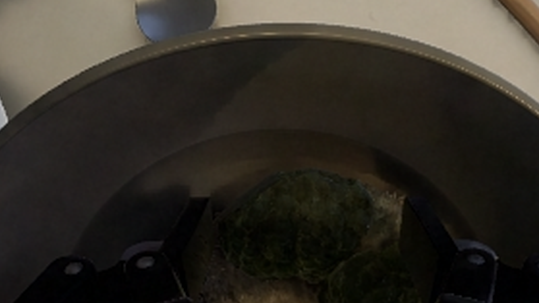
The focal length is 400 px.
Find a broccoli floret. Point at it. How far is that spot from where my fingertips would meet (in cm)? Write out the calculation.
Where the fingertips would meet: pixel (307, 213), depth ≈ 14.3 cm
Broccoli floret: pixel (300, 211), depth ≈ 13.7 cm
Ahead = object depth − fingertip depth = 13.7 − 14.3 = -0.6 cm
Right of the fingertips ≈ -0.3 cm
Down from the fingertips ≈ -0.2 cm
Distance = √(ahead² + right² + down²) = √((-0.6)² + (-0.3)² + (-0.2)²) = 0.7 cm
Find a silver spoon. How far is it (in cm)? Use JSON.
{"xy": [184, 8], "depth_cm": 19.4}
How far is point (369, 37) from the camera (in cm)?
7.2
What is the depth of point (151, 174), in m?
0.149
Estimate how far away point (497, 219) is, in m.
0.126
